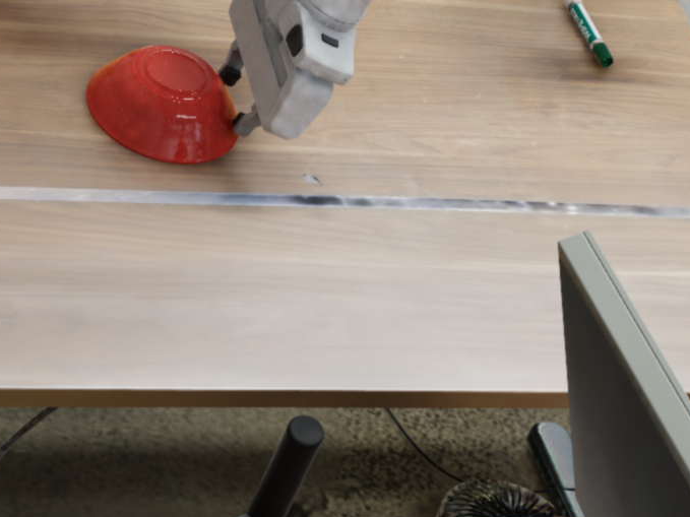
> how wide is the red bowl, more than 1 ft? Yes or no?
no
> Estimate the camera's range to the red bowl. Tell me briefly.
Somewhere near 7.1 ft.
